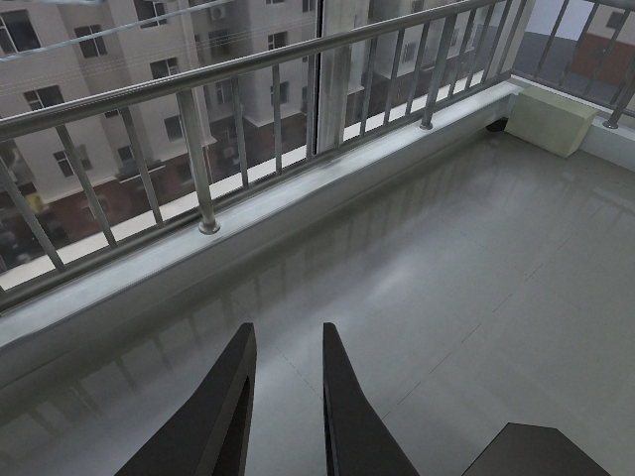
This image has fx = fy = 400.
Query: Given 0.5m, is the metal balcony railing located at <19, 291> nearer the camera than that?
Result: No
Query: the depth at the spot at pixel <330, 125>? Reply in plain English.
Result: 1.415m or so.
Query: what is distance of the spot at pixel <203, 395> to the camera
Reply in plain English.
Result: About 0.089m from the camera.
Query: Hey, which is nearer the camera, the spot at pixel <444, 13> or the spot at pixel <173, 454>? Reply in plain English.
Result: Closer: the spot at pixel <173, 454>
Query: I need to know: is the spot at pixel <346, 441> over 0.1m from the camera?
Result: No
Query: How far does the camera sit from the spot at pixel <400, 37>? Reply in plain English.
Result: I'd estimate 1.350m.
Query: Estimate how far from the lens the spot at pixel <206, 471> is. Reply in plain English.
Result: Looks like 0.077m.
Query: Find the distance between the metal balcony railing located at <19, 291> and the spot at pixel <330, 125>. Reply in plain English.
Result: It comes to 1.026m.
